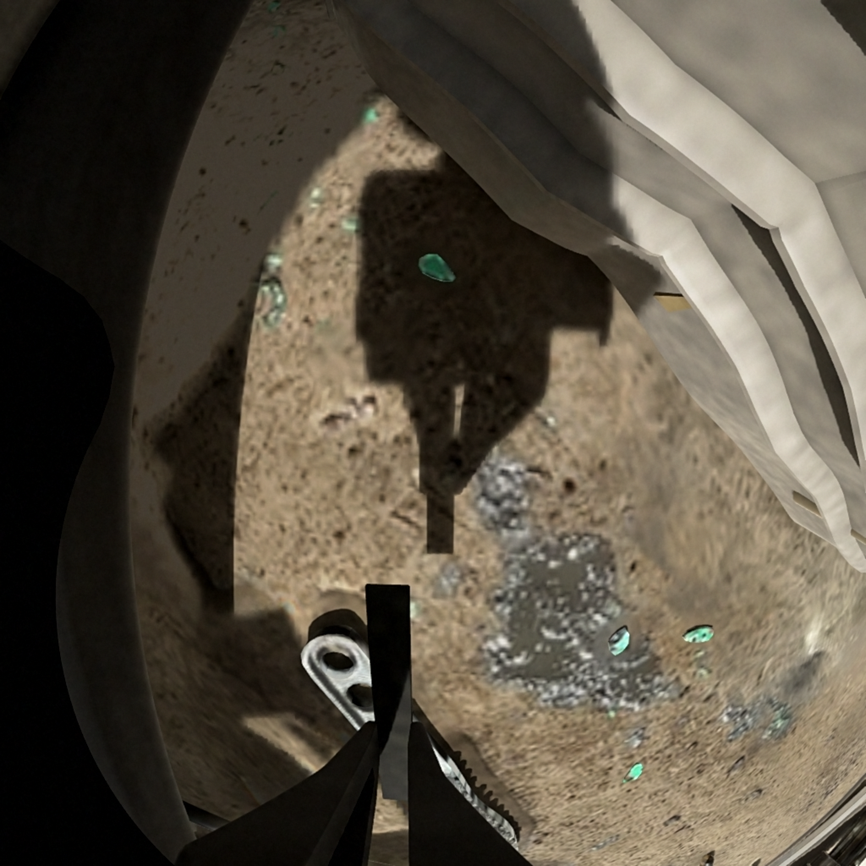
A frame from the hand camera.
Measured sideways from the fingers, the position of the flat metal bar at pixel [325, 674] is 3.7cm left.
In the pointing direction, the distance still to close between the jaws and the flat metal bar at pixel [325, 674] is 6.0cm.
